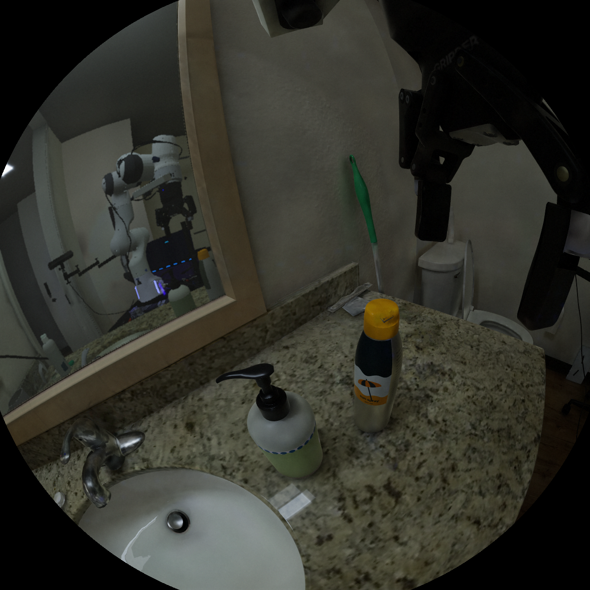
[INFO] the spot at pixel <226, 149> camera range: 29.2 centimeters.
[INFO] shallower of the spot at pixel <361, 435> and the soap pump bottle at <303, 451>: The soap pump bottle at <303, 451>.
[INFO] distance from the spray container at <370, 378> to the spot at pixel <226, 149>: 38.4 centimeters.
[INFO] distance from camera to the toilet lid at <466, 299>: 90.5 centimeters.
